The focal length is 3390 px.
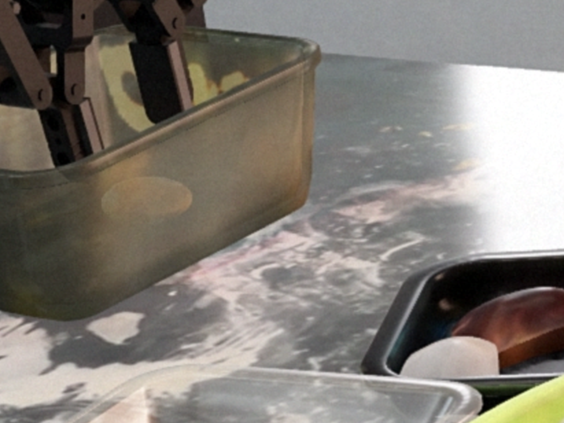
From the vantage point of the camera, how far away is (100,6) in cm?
189.9

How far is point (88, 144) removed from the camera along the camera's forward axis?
1392 mm

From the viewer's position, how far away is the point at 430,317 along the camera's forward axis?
1.286m

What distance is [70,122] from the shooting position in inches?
54.58

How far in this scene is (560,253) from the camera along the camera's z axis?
4.248ft

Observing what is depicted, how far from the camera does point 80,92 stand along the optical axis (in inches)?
54.31

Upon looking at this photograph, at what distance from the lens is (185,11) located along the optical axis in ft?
4.702
